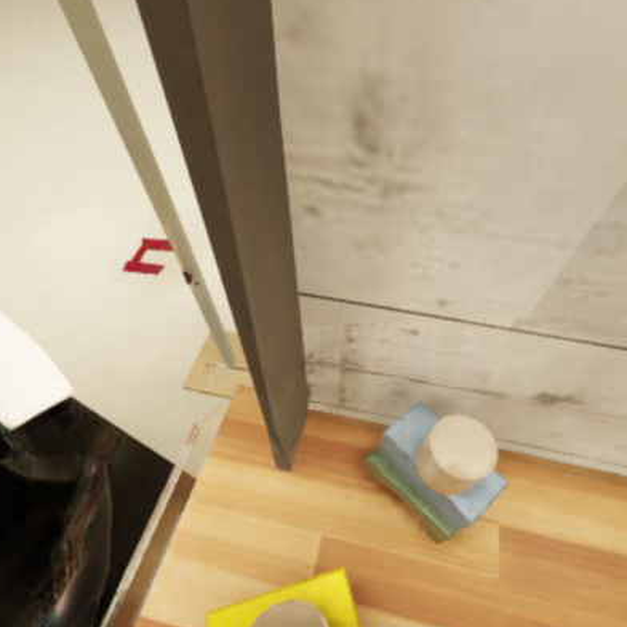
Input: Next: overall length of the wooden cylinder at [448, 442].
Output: 3.8 cm
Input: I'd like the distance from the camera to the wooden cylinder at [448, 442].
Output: 15.5 cm
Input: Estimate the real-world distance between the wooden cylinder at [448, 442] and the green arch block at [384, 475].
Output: 6.3 cm
